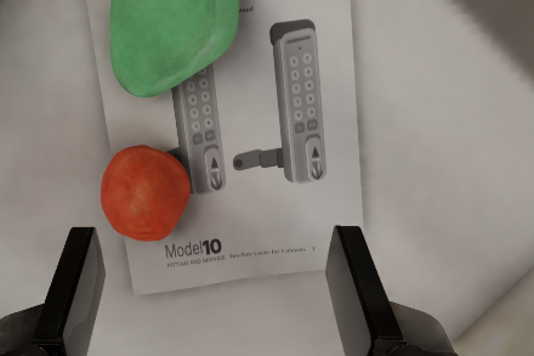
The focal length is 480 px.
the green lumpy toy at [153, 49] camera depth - 8.8 inches
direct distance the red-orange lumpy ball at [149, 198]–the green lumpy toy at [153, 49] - 3.0 inches
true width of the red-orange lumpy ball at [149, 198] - 1.9 inches
